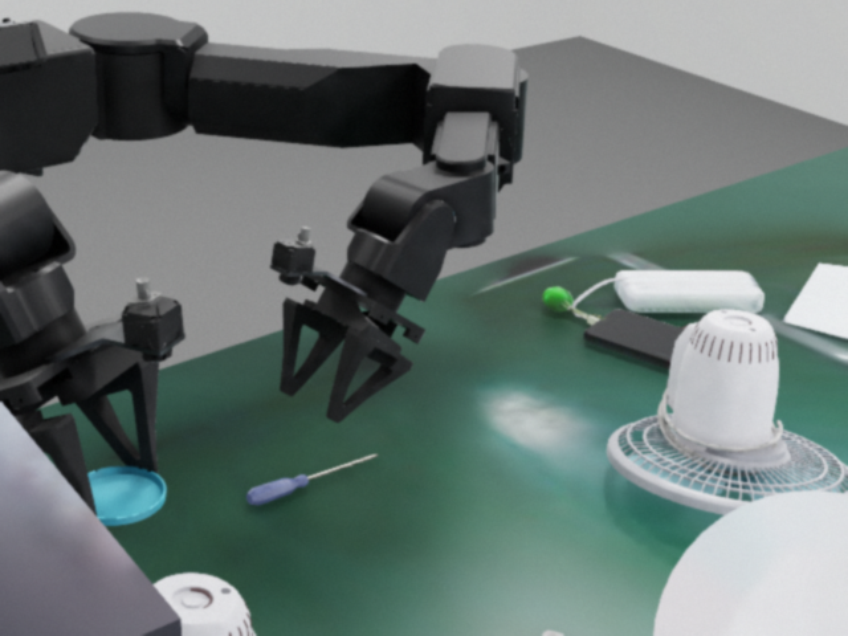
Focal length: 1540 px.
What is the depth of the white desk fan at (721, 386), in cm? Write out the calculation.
Real span ≈ 11.9 cm
Endpoints: (717, 445), (728, 310)
Span in pixels = √((728 - 717)² + (445 - 310)²) = 135 px
Depth = focal length · real span / span in pixels = 1540 · 11.9 / 135 = 135.7 cm
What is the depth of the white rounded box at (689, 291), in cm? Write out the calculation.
Real span ≈ 16.2 cm
Endpoints: (616, 291), (762, 291)
Span in pixels = 762 - 616 = 146 px
Depth = focal length · real span / span in pixels = 1540 · 16.2 / 146 = 170.9 cm
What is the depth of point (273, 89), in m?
1.534
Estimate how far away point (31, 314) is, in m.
0.872
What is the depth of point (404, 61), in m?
1.567
